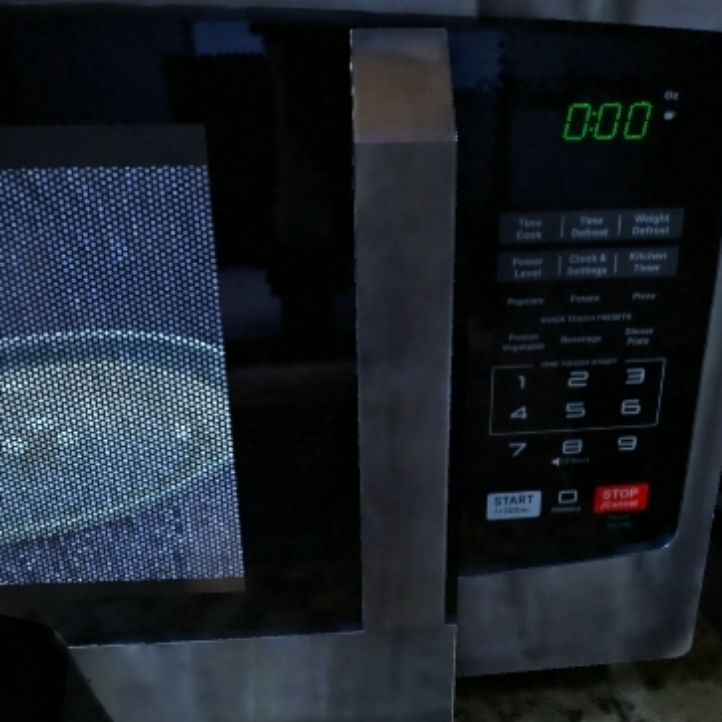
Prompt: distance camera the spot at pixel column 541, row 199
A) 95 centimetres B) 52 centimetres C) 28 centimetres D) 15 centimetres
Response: C

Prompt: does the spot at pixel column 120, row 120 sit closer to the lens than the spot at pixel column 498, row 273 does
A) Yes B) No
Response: A

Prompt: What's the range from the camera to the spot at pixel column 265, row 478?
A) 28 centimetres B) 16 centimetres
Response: A

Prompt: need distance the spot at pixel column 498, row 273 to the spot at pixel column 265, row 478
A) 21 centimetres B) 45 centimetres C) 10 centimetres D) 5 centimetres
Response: C

